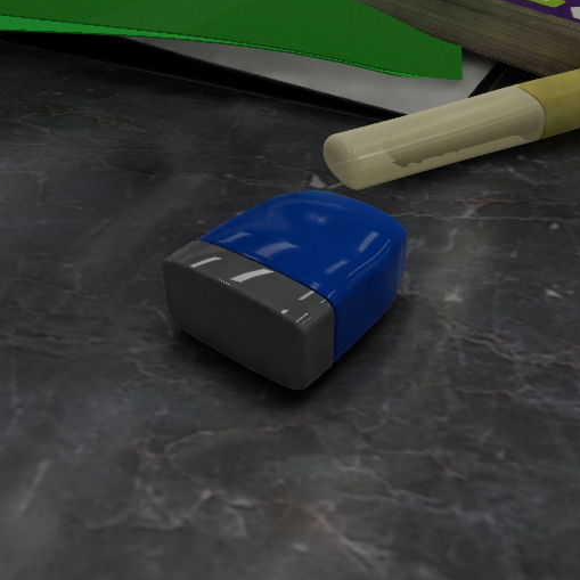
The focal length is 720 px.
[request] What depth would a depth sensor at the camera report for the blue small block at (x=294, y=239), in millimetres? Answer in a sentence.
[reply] Relative to the camera, the blue small block at (x=294, y=239) sits at a depth of 171 millimeters.
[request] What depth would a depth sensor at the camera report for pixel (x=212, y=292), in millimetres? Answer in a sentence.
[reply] Relative to the camera, pixel (x=212, y=292) sits at a depth of 163 millimeters.
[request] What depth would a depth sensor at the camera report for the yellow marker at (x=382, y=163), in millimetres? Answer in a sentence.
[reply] Relative to the camera, the yellow marker at (x=382, y=163) sits at a depth of 226 millimeters.
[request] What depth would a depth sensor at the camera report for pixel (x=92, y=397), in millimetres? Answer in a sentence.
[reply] Relative to the camera, pixel (x=92, y=397) sits at a depth of 166 millimeters.
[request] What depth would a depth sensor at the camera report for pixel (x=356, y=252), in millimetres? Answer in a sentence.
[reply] Relative to the camera, pixel (x=356, y=252) sits at a depth of 169 millimeters.
